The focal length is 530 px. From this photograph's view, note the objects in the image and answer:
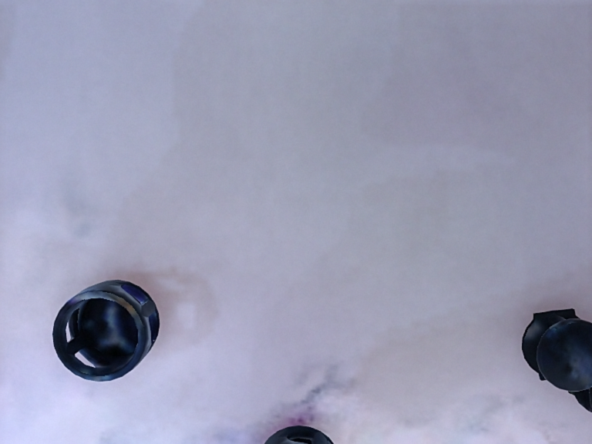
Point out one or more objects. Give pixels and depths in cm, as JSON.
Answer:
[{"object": "black housing", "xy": [104, 329], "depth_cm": 10.1}, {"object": "black plastic component", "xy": [553, 361], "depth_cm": 9.4}]

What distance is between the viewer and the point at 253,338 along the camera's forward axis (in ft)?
0.334

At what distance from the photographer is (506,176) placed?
10.0 cm

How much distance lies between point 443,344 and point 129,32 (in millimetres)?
83

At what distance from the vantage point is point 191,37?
9.8 cm

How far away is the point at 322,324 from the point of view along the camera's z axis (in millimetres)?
102

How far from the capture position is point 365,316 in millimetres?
102

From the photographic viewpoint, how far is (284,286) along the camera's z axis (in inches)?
3.99

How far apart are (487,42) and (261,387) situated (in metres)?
0.078

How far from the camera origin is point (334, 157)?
0.099m

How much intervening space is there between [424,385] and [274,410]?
0.029 m

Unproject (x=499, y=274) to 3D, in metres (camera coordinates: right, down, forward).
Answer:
(0.039, 0.010, 0.101)

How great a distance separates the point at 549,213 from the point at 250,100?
60mm

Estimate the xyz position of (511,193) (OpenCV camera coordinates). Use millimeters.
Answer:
(41, -5, 100)

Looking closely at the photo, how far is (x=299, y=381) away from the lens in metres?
0.103
